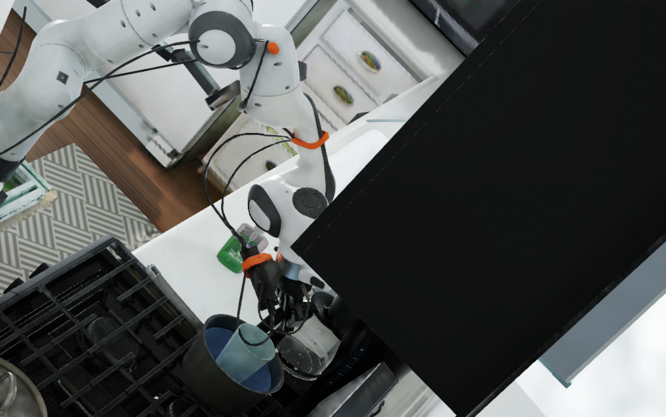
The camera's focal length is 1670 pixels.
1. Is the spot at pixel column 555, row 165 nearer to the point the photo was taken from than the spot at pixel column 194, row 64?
Yes.
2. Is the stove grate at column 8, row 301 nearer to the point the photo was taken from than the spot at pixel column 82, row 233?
Yes.
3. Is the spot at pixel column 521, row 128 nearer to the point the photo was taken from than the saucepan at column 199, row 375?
Yes.
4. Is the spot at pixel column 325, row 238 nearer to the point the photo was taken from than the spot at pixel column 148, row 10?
Yes.
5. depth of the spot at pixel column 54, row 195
3.51 meters.
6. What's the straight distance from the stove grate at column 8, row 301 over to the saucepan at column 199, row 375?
0.39 meters.
